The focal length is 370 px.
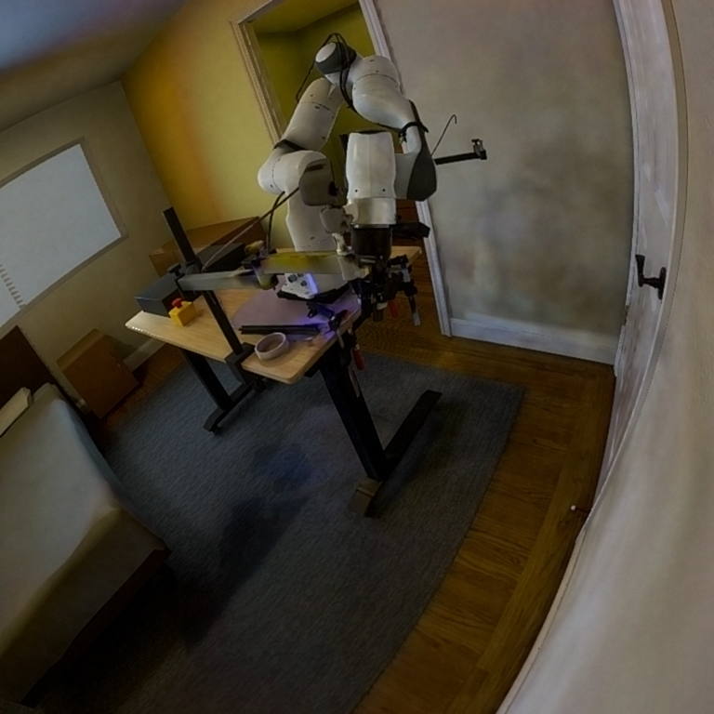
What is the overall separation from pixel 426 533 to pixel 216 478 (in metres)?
1.066

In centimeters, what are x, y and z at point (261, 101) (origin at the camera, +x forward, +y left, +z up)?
(168.0, 53.4, 143.0)

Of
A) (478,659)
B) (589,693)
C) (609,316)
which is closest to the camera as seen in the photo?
(589,693)

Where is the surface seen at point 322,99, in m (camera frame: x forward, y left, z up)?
(0.787, 0.090, 0.660)

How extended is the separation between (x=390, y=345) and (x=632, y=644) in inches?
78.93

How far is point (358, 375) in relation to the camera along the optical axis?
2.023 m

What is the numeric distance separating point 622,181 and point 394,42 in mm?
1070

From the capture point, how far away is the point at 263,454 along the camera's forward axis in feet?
5.717

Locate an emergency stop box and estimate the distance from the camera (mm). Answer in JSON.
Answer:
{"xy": [185, 316], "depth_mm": 1240}

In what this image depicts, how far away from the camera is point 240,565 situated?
1276 millimetres

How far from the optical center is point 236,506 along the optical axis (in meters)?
1.524

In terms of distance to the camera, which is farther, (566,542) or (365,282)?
(566,542)

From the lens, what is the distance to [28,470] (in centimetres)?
124.0

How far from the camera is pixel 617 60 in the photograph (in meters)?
0.741

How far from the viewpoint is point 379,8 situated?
1048 millimetres

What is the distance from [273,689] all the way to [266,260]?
129.6cm

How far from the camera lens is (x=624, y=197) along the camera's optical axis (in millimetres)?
1061

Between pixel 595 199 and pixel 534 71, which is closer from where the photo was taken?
pixel 534 71
